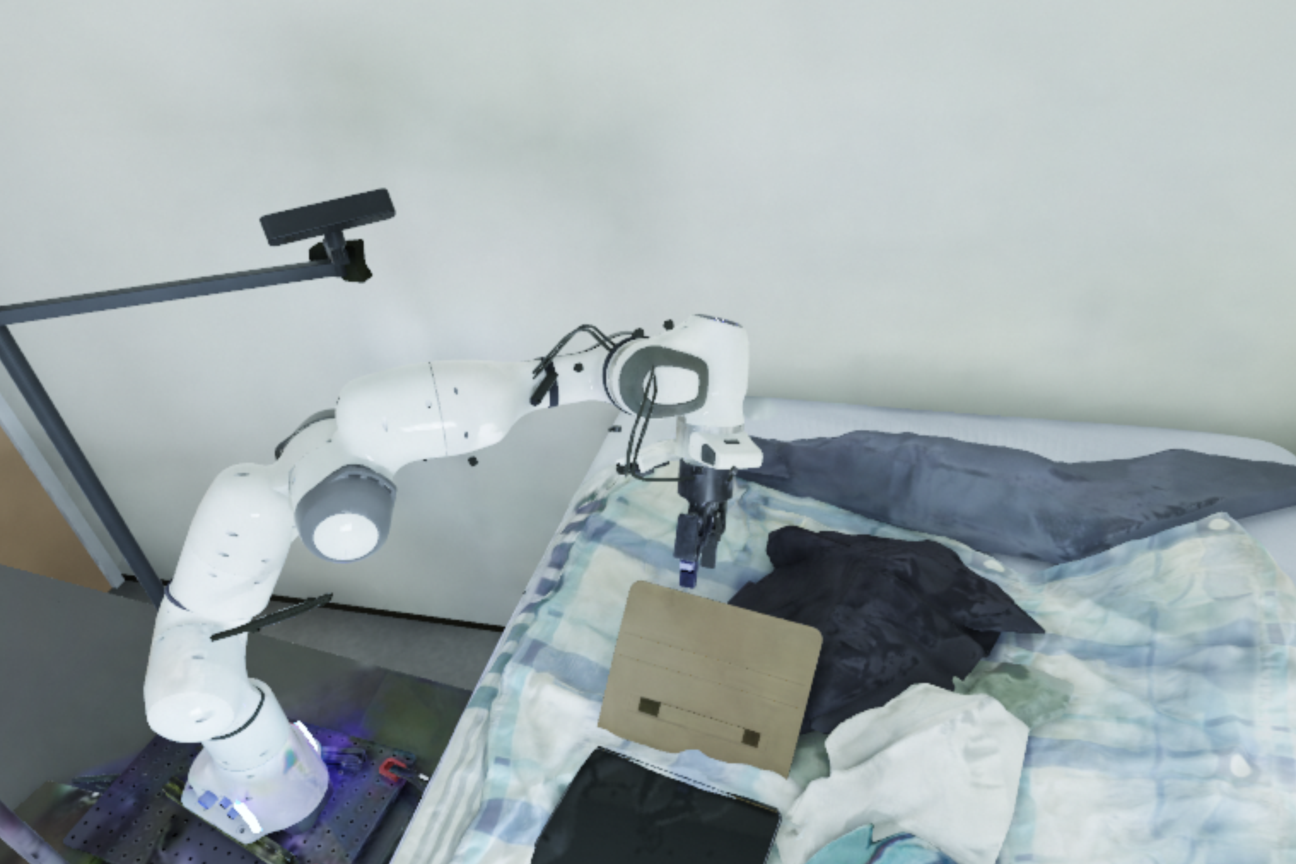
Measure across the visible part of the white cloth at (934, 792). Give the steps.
True size ≈ 22.6 cm
Edges: (830, 773), (1013, 807)
Apparent size = √((1013 - 830)² + (807 - 773)²) = 186 px
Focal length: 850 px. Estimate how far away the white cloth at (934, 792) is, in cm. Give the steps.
Depth = focal length · true size / apparent size = 850 · 22.6 / 186 = 103.3 cm
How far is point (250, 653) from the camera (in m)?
1.625
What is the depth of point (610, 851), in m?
1.087
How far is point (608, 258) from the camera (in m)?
1.749
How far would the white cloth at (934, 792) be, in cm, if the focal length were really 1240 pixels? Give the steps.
Depth = focal length · true size / apparent size = 1240 · 22.6 / 186 = 150.7 cm
